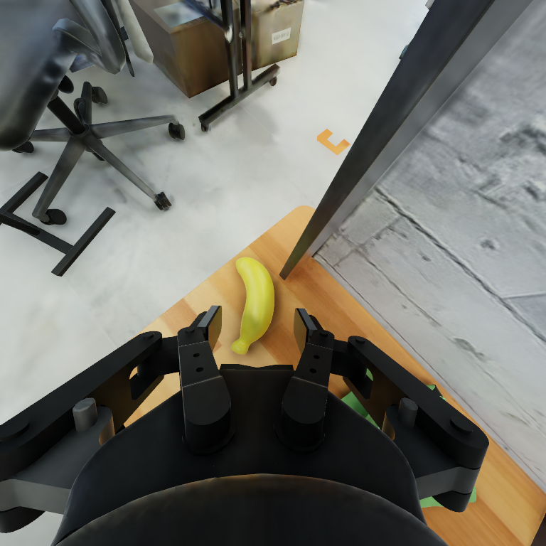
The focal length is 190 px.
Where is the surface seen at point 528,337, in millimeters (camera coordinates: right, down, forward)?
(139, 35, 106)

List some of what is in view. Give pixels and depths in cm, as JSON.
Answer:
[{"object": "office chair", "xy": [56, 36], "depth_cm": 46.7}, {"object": "yellow banana", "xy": [257, 276], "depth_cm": 18.5}]

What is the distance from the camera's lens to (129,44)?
1070 mm

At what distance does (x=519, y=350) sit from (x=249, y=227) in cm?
81.8

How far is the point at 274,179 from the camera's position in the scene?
92.6 cm

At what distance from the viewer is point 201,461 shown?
1.85 inches

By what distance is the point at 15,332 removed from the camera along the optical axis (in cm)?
68.5

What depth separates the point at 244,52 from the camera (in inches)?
32.83

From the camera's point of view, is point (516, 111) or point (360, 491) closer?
point (360, 491)

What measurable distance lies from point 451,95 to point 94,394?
0.161 metres

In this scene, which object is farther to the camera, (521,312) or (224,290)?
(224,290)

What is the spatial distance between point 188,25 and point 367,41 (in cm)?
114.2

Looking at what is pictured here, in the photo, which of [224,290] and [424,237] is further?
[224,290]

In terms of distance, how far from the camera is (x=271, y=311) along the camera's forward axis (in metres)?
0.186

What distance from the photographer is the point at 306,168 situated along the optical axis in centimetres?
95.7

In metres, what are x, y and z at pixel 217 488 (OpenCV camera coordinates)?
(-0.006, 0.025, 0.023)

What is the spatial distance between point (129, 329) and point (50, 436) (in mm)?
829

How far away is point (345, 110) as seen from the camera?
1.073m
